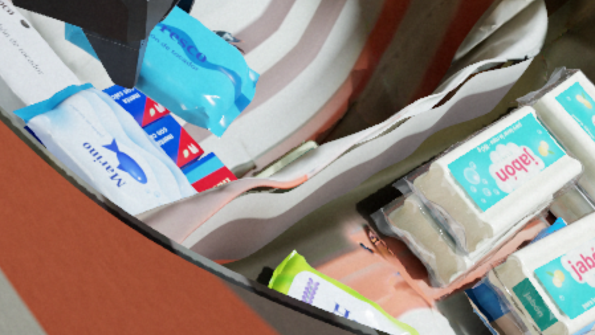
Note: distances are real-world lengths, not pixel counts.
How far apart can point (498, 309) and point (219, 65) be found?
9.66 inches

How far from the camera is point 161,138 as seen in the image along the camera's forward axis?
732 millimetres

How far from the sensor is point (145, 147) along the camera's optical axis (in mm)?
687

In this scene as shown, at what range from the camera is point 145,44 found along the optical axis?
20.32 inches

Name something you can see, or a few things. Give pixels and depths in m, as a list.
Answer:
- light blue soap bar (220,77): 0.561 m
- wrapped soap bar (525,180): 0.713 m

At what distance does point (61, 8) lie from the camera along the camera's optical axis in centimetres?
44.7

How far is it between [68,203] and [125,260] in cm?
2.3

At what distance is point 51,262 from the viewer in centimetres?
29.3

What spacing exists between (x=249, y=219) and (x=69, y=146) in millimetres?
126

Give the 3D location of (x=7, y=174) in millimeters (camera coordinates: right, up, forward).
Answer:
(-78, -2, 300)

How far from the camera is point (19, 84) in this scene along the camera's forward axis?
2.445ft

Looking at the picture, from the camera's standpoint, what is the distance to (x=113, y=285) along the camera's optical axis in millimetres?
285

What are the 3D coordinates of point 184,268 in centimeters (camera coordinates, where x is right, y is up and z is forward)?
(-2.8, -2.5, 27.7)

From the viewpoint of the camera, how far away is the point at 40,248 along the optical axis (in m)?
0.294

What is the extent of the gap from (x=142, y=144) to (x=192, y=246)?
0.133 meters
